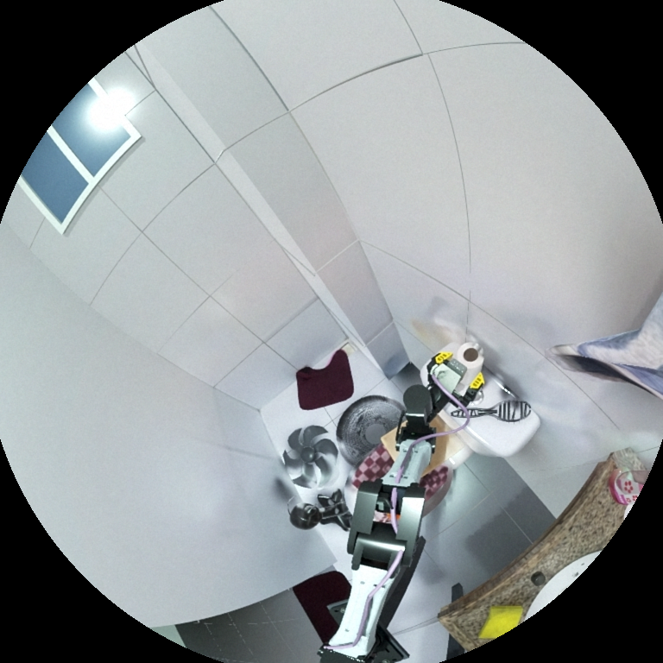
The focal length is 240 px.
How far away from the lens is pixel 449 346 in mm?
645

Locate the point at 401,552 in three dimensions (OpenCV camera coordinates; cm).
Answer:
(8.9, 27.9, 20.3)

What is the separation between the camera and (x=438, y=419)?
82.7 cm

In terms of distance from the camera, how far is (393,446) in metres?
0.849

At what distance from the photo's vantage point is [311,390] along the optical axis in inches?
65.01

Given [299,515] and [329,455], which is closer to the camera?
[299,515]

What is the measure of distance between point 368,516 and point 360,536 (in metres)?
0.034

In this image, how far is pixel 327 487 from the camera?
3.898ft

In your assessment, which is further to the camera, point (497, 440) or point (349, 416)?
point (349, 416)

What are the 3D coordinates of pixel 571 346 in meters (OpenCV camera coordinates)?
(0.332, 0.021, 0.212)

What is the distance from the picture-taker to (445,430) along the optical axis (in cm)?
79.1

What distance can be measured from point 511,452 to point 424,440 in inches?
10.25

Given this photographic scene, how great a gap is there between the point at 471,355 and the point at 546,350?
261 millimetres

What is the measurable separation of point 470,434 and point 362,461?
20.90 inches

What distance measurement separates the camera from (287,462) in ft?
4.509

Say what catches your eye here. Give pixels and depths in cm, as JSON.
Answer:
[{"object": "toilet lid", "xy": [432, 502], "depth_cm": 67.3}, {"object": "maroon toilet mat", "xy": [335, 375], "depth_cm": 163.5}, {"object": "dark grey fan grille", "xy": [381, 428], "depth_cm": 129.8}, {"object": "grey fan blade", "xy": [306, 480], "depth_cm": 125.9}, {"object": "white toilet tank", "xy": [500, 438], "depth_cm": 44.6}, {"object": "black hairbrush", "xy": [486, 411], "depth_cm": 48.7}]

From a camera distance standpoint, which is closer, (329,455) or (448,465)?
(448,465)

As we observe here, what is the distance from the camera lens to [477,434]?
482 mm
